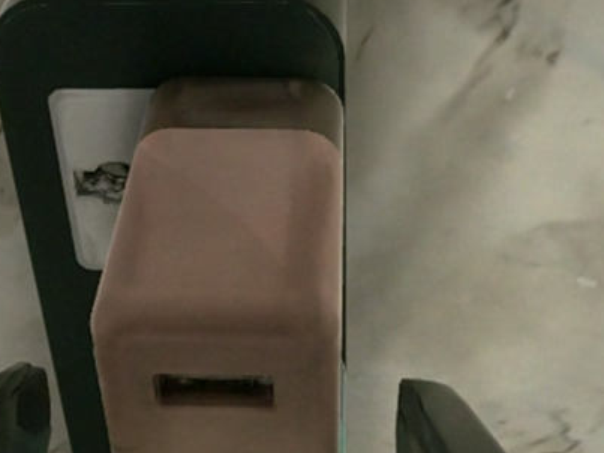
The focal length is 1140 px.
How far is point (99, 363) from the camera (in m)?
0.122
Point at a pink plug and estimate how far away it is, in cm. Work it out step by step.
Location: (198, 441)
Edges: (96, 301), (341, 304)
Span in pixels = sqrt((341 - 96)^2 + (304 - 301)^2) = 245 px
True span: about 2.6 cm
Depth = focal length * true span / span in pixels = 1140 * 2.6 / 245 = 12.1 cm
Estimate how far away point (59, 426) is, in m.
0.245
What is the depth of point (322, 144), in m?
0.141
